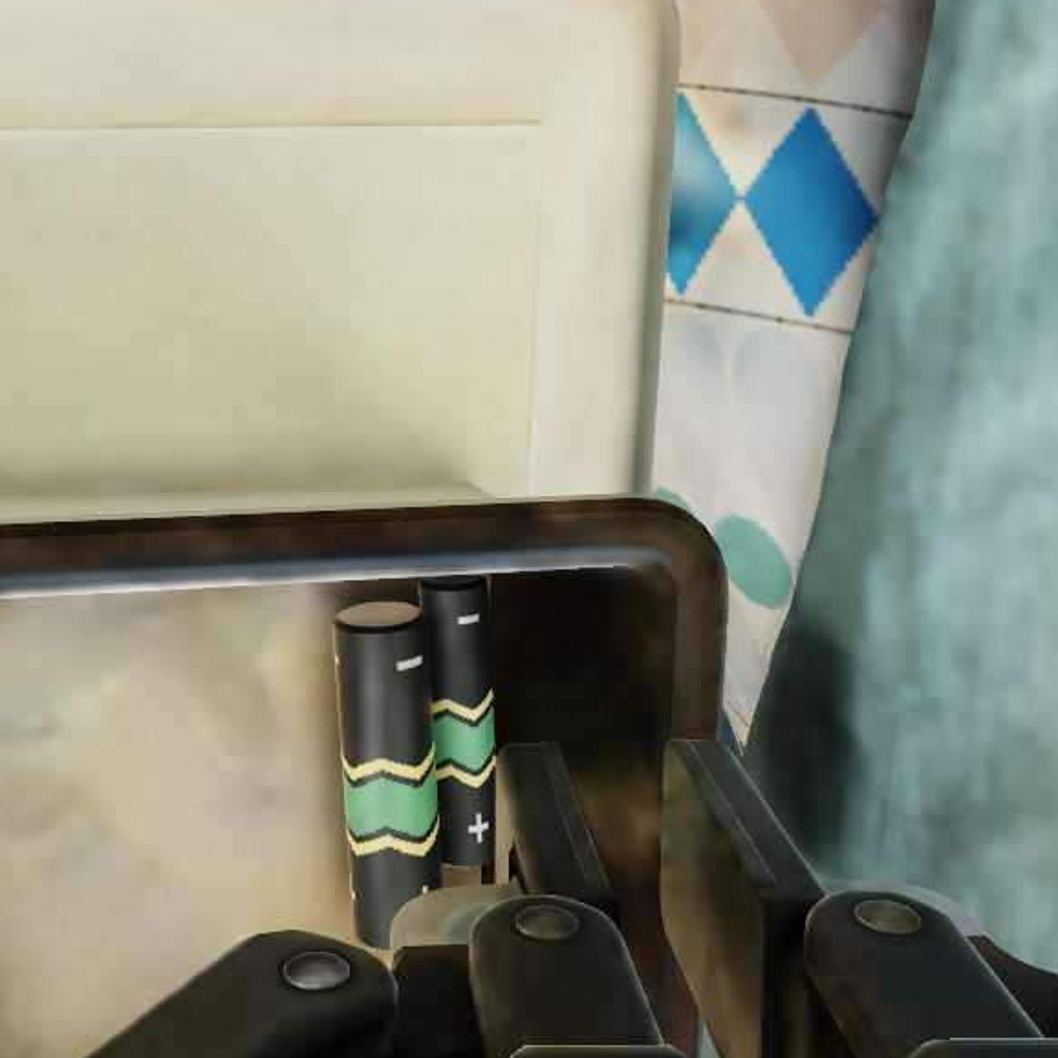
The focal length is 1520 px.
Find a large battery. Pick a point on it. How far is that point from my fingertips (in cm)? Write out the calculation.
Where the fingertips would meet: at (610, 828), depth: about 16.4 cm
Large battery: at (377, 742), depth: about 20.7 cm
Ahead = object depth - fingertip depth = 20.7 - 16.4 = 4.3 cm
Right of the fingertips: about -2.4 cm
Down from the fingertips: about 0.1 cm
Distance = sqrt(ahead^2 + right^2 + down^2) = sqrt(4.3^2 + (-2.4)^2 + 0.1^2) = 4.9 cm
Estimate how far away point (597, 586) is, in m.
0.198
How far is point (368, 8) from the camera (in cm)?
23.0
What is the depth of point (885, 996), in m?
0.107
